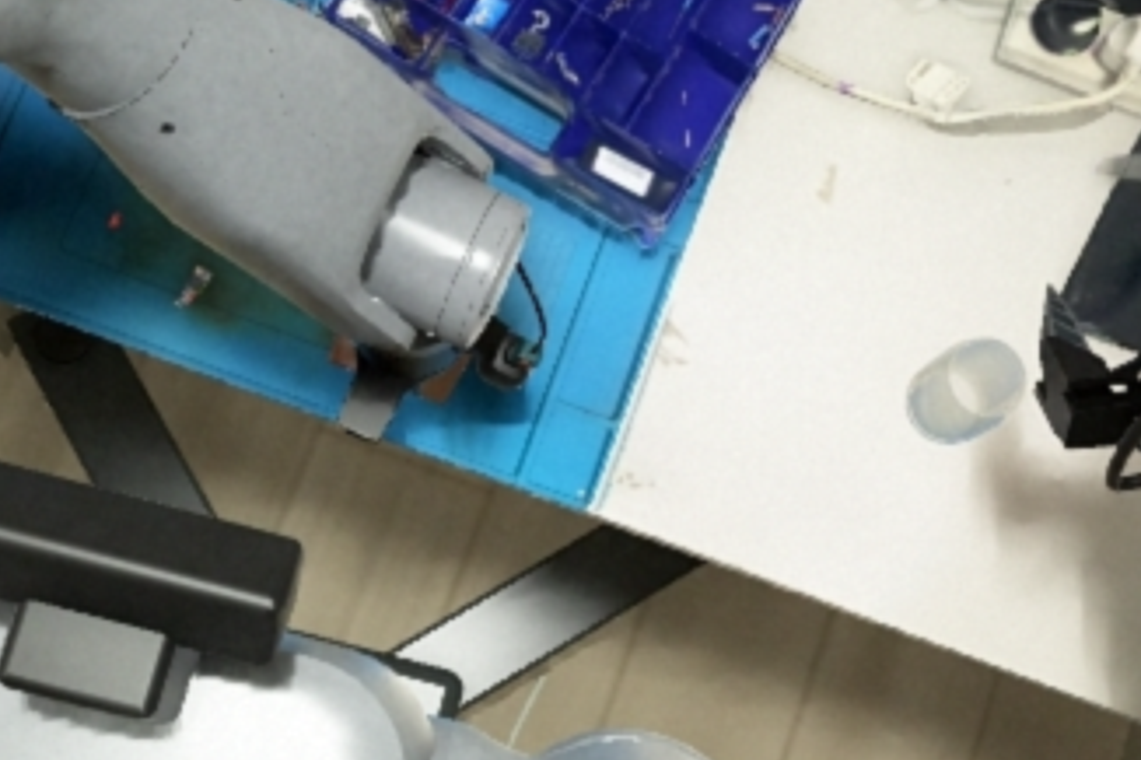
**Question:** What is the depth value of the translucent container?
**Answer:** 1152 mm

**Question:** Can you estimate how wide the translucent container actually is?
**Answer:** 58 mm

